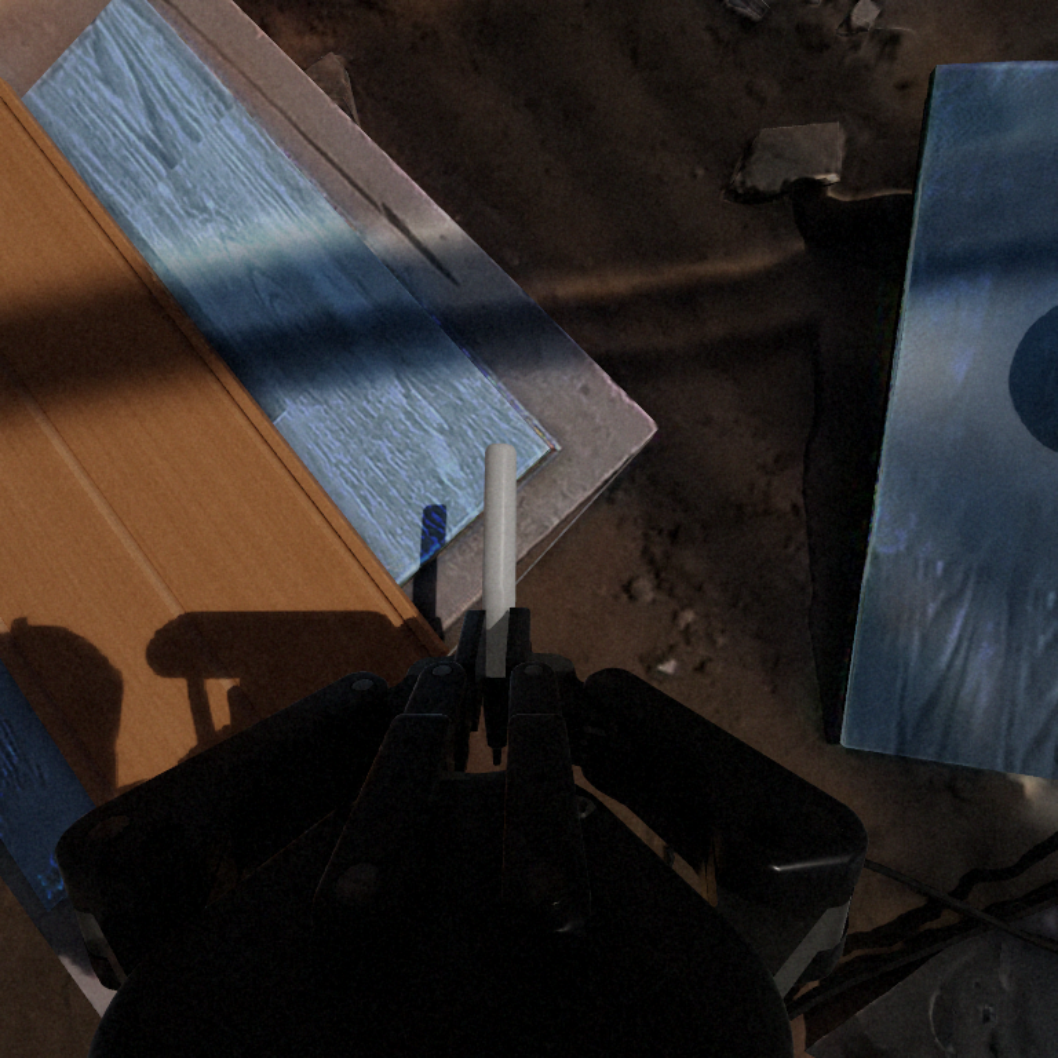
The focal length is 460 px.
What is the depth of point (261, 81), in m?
0.29
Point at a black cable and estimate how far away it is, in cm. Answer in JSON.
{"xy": [872, 864], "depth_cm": 26.8}
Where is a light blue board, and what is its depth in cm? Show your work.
Location: (226, 265)
Edge pixels: (207, 338), (341, 218)
Size in pixels = sqrt((341 - 207)^2 + (338 - 218)^2) = 180 px
Real size ≈ 10.5 cm
Distance = focal length * real size / size in pixels = 460 * 10.5 / 180 = 26.8 cm
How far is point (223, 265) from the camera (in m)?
0.27
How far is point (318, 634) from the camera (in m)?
0.25
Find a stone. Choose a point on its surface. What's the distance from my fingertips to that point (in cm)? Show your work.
Where the fingertips would meet: at (498, 636), depth ≈ 16.4 cm
Stone: at (790, 149), depth ≈ 33.4 cm
Ahead = object depth - fingertip depth = 33.4 - 16.4 = 17.0 cm
Right of the fingertips ≈ 19.9 cm
Down from the fingertips ≈ -31.1 cm
Straight-line distance = sqrt(ahead^2 + right^2 + down^2) = sqrt(17.0^2 + 19.9^2 + (-31.1)^2) = 40.6 cm
